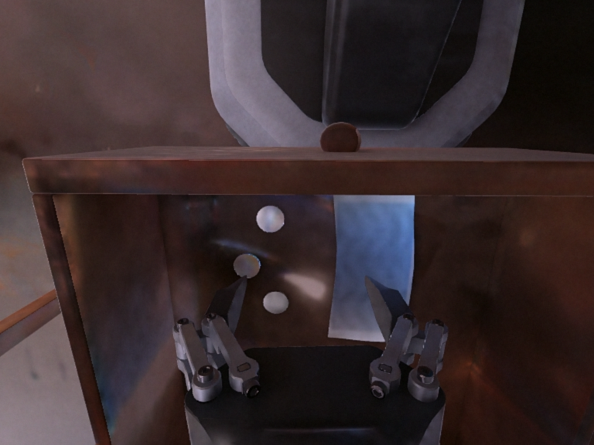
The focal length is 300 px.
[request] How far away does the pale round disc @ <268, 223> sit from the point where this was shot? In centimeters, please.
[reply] 26.6cm.
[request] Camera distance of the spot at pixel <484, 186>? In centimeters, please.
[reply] 14.8cm.
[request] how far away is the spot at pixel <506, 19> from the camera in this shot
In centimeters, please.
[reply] 42.7cm.
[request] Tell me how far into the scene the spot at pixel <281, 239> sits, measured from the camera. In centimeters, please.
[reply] 27.3cm.
